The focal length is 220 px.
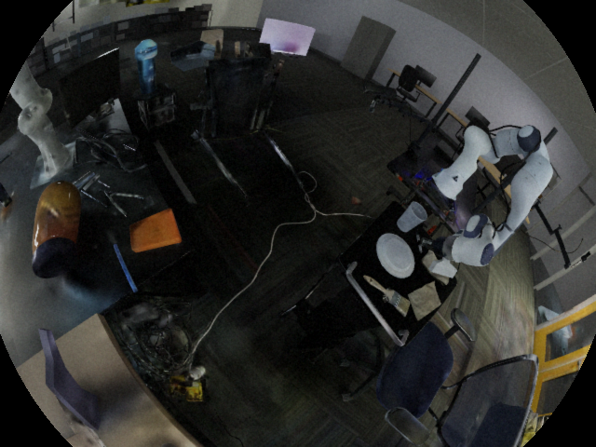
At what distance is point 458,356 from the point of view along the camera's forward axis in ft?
4.29

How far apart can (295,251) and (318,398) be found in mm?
952

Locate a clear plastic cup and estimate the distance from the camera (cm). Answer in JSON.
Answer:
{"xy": [413, 220], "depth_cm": 78.1}

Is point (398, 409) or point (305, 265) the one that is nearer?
point (398, 409)

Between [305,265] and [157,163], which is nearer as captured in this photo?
[305,265]

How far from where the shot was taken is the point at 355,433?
85.4 centimetres

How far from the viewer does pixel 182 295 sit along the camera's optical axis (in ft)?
3.46

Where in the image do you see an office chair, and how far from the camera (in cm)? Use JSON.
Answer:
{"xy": [415, 374], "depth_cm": 71.3}

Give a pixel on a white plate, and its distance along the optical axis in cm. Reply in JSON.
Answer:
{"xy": [403, 262], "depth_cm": 74.7}

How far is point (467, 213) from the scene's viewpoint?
1.03m

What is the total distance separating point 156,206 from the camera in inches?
30.11

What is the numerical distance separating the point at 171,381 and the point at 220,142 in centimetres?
189.4

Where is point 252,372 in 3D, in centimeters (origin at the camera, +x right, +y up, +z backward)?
(-24.2, -79.4, -96.7)

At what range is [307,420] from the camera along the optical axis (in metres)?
0.87

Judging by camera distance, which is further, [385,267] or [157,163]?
[157,163]

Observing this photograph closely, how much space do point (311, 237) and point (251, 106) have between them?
1.28 metres

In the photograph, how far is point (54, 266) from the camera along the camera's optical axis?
1.381ft

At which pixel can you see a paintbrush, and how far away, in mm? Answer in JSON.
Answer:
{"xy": [399, 302], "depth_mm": 644}

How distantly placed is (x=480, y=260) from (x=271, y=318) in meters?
1.07

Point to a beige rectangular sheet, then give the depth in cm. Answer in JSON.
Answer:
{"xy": [430, 298], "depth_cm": 70.0}

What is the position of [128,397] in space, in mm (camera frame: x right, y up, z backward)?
(-390, -401, -280)

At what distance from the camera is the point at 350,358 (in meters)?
1.06
